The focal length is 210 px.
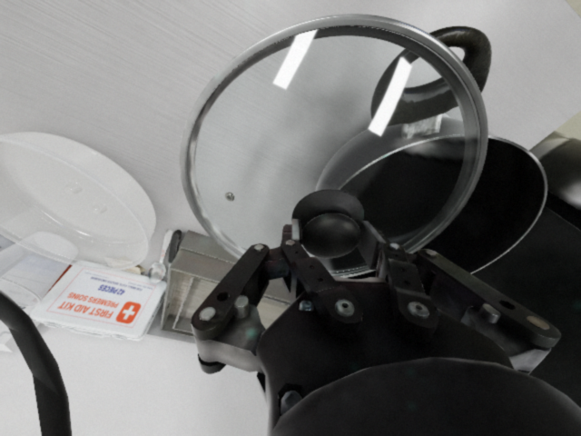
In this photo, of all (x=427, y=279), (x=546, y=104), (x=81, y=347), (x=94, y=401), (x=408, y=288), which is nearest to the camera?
(x=408, y=288)

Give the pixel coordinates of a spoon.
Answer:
(157, 269)

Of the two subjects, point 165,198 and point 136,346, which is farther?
point 136,346

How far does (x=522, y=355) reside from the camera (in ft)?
0.241

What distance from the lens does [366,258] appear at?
0.147m

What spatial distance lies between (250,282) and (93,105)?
338 mm

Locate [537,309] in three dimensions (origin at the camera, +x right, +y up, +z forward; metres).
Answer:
(0.321, -0.118, 0.267)

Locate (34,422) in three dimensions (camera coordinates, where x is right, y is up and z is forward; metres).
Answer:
(-0.457, -0.365, 0.367)

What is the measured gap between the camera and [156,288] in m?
0.497

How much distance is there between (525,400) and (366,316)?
4.7cm

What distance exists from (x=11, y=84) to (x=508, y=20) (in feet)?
1.828

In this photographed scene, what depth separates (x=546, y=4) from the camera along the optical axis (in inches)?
7.55

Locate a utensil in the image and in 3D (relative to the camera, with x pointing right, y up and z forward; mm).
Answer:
[172,254], at (-250, -78, 435)

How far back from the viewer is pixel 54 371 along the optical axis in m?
0.061

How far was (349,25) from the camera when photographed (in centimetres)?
10.9

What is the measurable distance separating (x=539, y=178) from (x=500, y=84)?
12.0 centimetres

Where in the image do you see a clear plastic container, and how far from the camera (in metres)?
[103,225], 0.402 metres

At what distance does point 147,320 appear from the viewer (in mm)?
456

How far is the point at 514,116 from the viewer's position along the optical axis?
0.831ft

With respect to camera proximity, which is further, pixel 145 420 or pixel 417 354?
pixel 145 420
